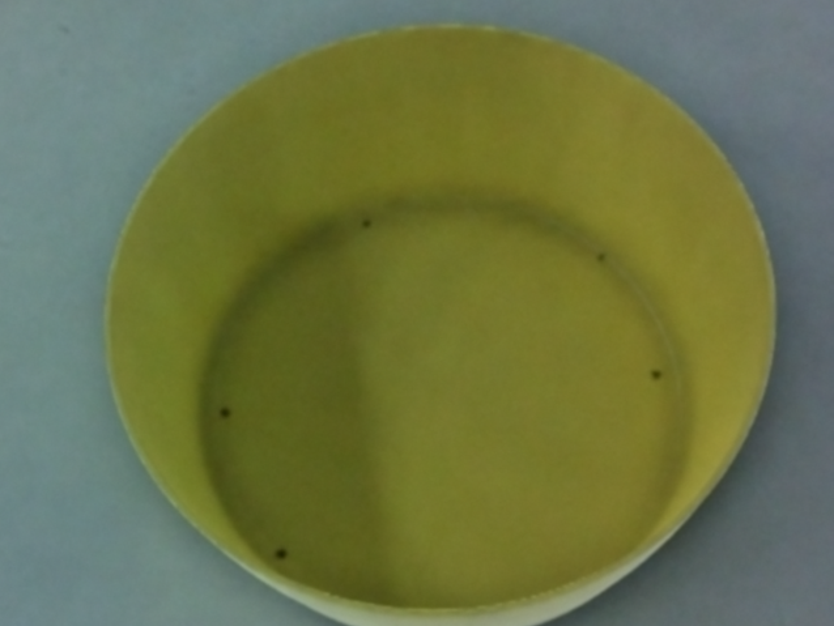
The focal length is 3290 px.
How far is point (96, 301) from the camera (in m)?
0.642
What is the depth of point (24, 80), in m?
0.665
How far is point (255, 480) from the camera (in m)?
0.619
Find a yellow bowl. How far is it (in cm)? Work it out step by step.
Location: (514, 238)
Edge pixels: (234, 560), (645, 81)
Span in pixels = √((645 − 234)² + (560 − 81)²) = 631 px
Physical span ≈ 11.5 cm
Depth = focal length × physical span / span in pixels = 3290 × 11.5 / 631 = 60.0 cm
